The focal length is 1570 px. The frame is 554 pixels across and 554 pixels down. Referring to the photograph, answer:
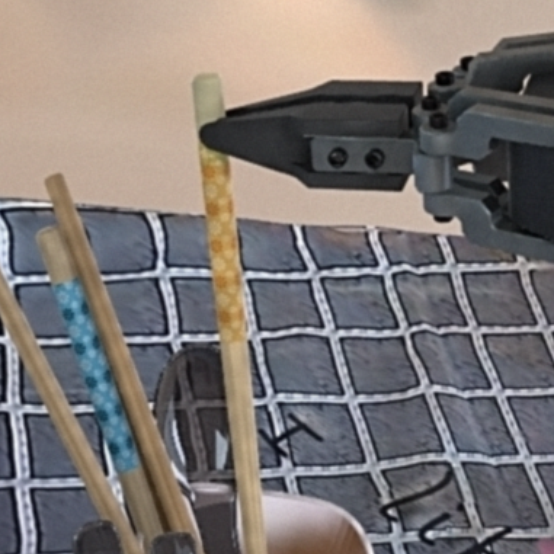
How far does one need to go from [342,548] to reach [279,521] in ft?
0.076

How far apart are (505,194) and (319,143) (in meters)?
0.051

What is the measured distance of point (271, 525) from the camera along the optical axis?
0.541 meters

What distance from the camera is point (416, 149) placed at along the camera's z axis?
15.79 inches

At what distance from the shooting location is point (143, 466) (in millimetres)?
512

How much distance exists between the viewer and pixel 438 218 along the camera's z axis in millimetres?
405

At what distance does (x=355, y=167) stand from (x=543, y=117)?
59mm

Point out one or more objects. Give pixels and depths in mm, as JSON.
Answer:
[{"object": "blue patterned chopstick", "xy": [50, 237], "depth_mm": 483}, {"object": "orange patterned chopstick", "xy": [213, 90], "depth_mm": 430}, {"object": "plain wooden chopstick", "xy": [108, 502], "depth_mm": 488}]

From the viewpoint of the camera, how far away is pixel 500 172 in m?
0.434

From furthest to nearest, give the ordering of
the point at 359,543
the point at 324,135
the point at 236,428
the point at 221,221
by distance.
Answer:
the point at 359,543
the point at 236,428
the point at 221,221
the point at 324,135

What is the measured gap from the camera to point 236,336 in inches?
18.29

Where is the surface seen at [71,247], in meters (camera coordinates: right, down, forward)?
(-0.063, -0.009, 0.486)

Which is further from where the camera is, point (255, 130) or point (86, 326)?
point (86, 326)

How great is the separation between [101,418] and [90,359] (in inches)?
0.78

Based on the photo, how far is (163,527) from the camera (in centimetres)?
51.7

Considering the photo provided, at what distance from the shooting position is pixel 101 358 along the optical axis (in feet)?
1.626

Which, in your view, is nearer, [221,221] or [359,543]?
[221,221]

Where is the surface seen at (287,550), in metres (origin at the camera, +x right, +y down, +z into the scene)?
(0.004, 0.095, 0.549)
